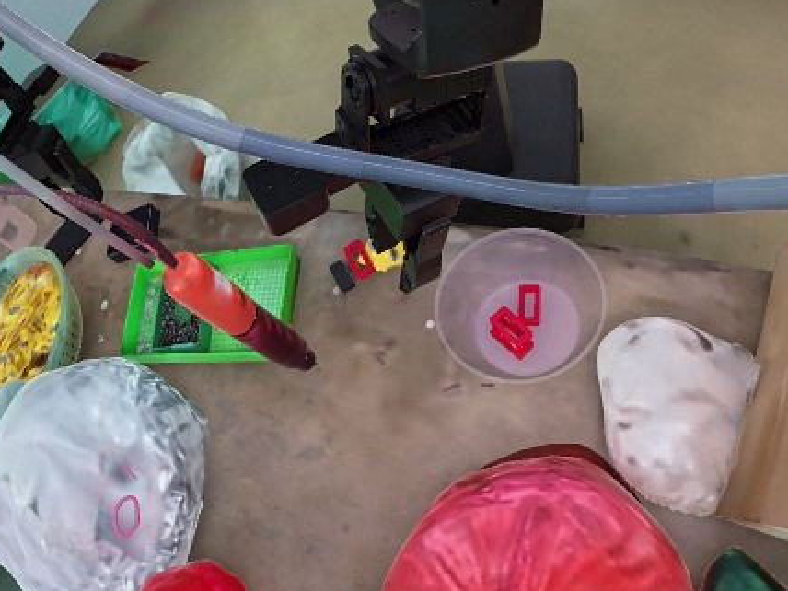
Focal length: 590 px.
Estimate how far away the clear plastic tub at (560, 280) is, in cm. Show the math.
Actual span ≈ 16.9 cm
Edge pixels: (434, 306), (607, 306)
Apparent span = 607 - 434 = 173 px
Depth = focal length · actual span / apparent span = 590 · 16.9 / 173 = 57.6 cm
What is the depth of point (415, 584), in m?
0.448
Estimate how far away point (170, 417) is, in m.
0.598
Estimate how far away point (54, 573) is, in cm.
46.3
